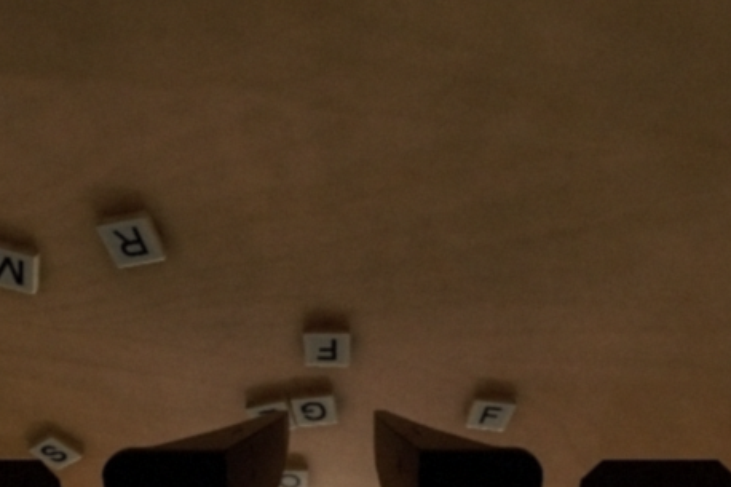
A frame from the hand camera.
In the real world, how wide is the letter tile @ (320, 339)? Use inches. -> I'd estimate 0.7 in.
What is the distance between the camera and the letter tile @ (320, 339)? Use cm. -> It's roughly 23.7 cm from the lens.
